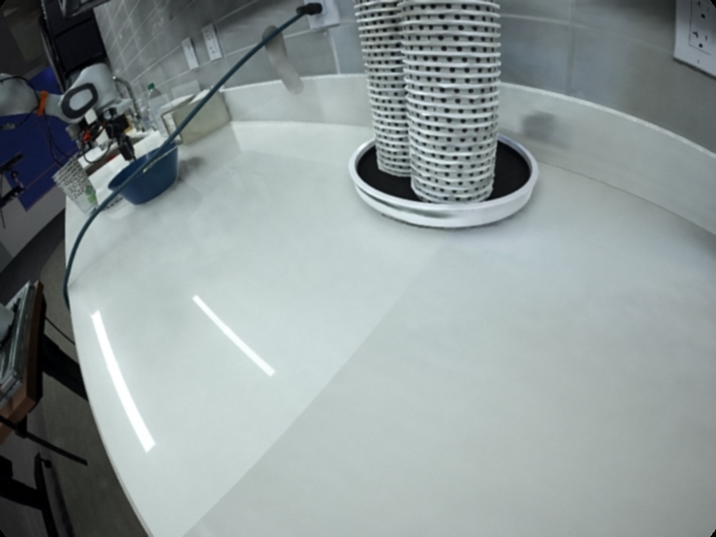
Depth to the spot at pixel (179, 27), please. Around 651 millimeters
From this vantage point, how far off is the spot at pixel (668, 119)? Around 204 millimeters
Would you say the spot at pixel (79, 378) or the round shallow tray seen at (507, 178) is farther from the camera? The spot at pixel (79, 378)
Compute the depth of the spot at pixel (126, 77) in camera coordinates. Around 1203 millimeters
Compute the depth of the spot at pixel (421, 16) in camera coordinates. Around 173 millimeters
